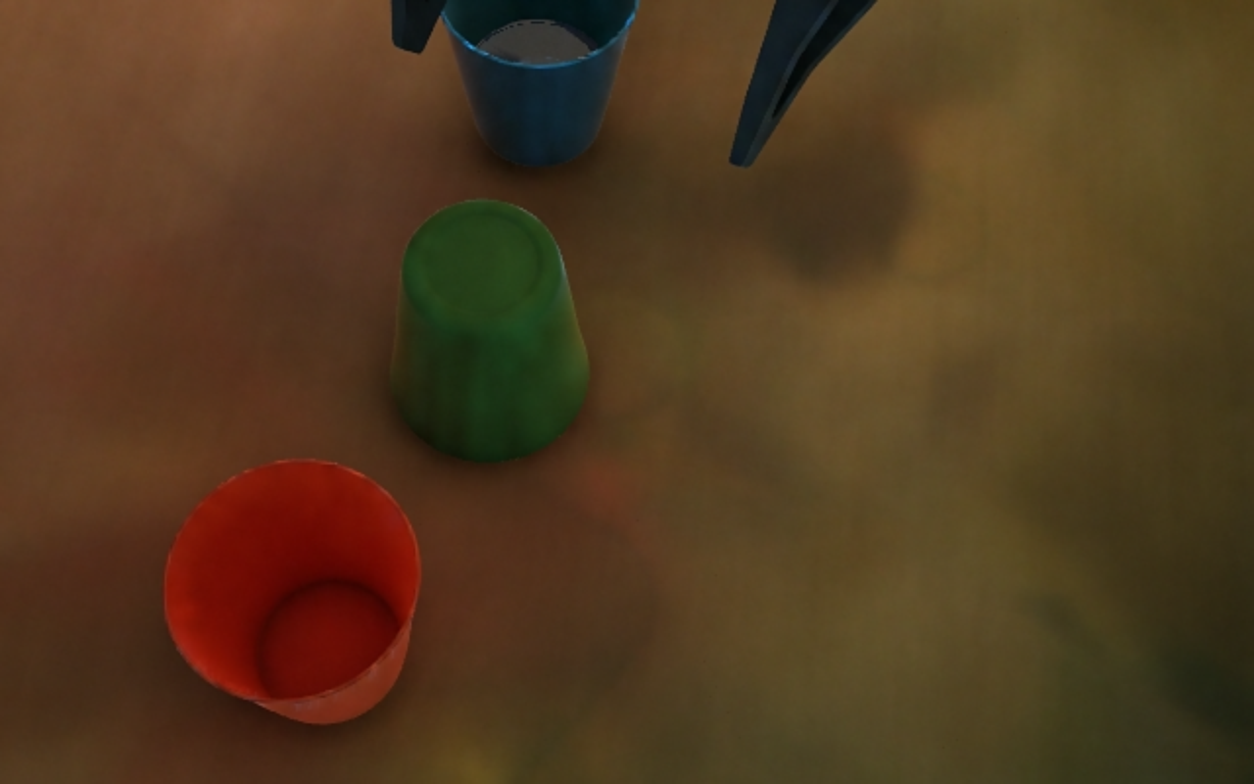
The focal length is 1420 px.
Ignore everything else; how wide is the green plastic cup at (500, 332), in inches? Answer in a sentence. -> The real-world width of the green plastic cup at (500, 332) is close to 2.6 in.
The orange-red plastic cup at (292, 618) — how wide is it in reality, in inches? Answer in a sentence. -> To fit around the orange-red plastic cup at (292, 618), the fingers should spread 3.1 in.
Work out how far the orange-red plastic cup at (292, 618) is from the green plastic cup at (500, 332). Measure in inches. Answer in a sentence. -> The Euclidean distance from the orange-red plastic cup at (292, 618) to the green plastic cup at (500, 332) measures 5.1 in.
